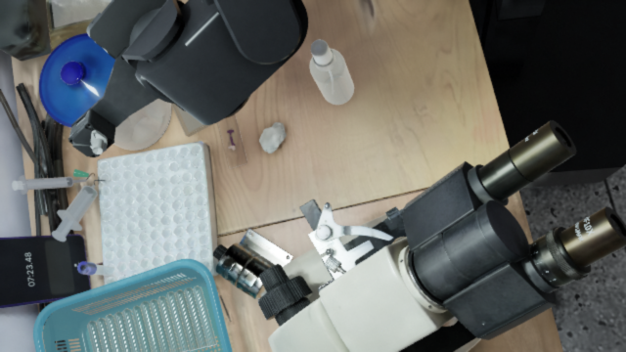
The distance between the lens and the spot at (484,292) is 45cm.
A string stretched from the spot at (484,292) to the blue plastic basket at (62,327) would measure 57cm.
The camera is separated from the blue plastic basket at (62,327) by 82cm.
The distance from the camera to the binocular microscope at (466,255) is 44cm.
